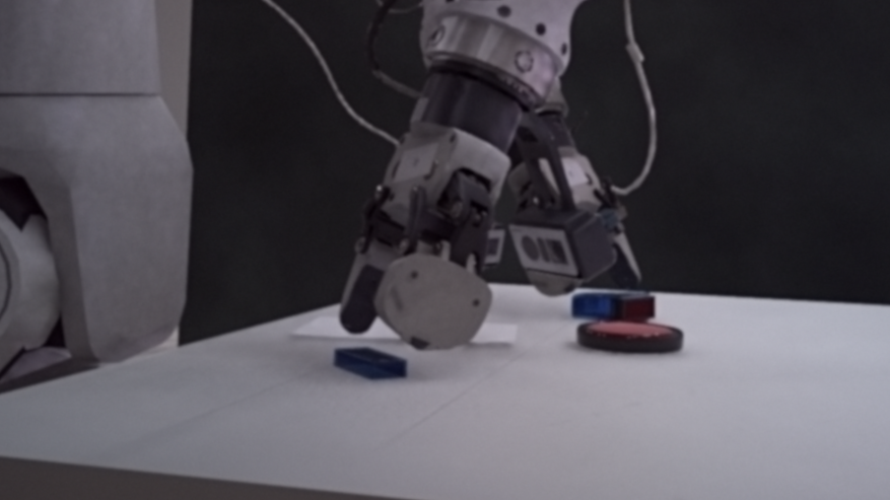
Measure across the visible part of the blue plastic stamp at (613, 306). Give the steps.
Real span ≈ 6.6 cm
Edges: (571, 306), (655, 306)
Span in the image = 655 - 571 = 84 px
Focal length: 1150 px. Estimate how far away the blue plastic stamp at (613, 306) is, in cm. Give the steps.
Depth = focal length * real span / span in the image = 1150 * 6.6 / 84 = 90.4 cm
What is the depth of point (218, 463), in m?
0.42
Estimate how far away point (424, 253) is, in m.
0.60
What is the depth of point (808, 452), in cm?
46.9
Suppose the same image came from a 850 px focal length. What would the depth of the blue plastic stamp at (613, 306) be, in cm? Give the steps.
Depth = focal length * real span / span in the image = 850 * 6.6 / 84 = 66.8 cm
